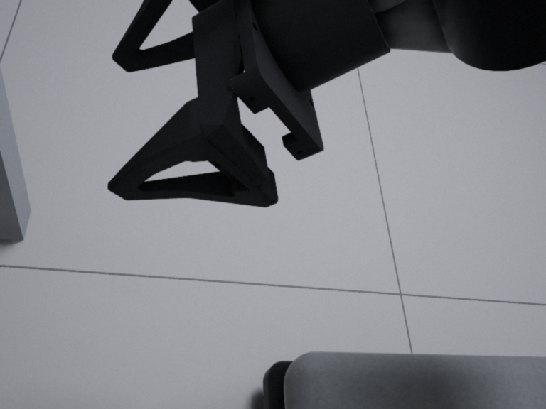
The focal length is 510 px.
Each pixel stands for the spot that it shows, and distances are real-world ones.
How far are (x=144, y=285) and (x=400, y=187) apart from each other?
59.6cm

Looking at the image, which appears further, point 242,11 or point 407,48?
point 407,48

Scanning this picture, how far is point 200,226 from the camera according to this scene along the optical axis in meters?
0.948

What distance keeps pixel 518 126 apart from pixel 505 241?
0.404 m

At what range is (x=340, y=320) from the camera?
36.36 inches

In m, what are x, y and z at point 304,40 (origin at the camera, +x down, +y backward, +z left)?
(-0.070, -0.219, -0.013)

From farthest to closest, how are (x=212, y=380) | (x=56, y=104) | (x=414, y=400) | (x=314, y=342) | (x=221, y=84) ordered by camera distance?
(x=56, y=104) > (x=314, y=342) > (x=212, y=380) > (x=414, y=400) > (x=221, y=84)

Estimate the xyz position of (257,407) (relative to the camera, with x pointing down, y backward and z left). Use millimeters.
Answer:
(318, -803, 25)

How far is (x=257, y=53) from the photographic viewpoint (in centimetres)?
20.4

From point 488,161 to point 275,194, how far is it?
3.765ft

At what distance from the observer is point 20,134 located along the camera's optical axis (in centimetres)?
94.8

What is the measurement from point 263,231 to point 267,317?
0.560 ft

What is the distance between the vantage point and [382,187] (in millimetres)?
1124

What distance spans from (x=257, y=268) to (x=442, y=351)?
1.229ft

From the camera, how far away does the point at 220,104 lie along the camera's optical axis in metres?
0.202

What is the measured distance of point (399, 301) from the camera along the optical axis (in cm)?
97.9

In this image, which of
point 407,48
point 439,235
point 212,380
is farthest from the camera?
point 439,235

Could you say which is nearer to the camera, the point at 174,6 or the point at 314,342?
the point at 314,342

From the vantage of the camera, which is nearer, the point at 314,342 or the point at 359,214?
the point at 314,342

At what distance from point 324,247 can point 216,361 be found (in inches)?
12.11

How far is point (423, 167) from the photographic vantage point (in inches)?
46.88

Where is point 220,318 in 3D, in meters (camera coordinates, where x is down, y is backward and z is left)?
(0.192, -0.864, 0.088)

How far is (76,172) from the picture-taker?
3.077 feet
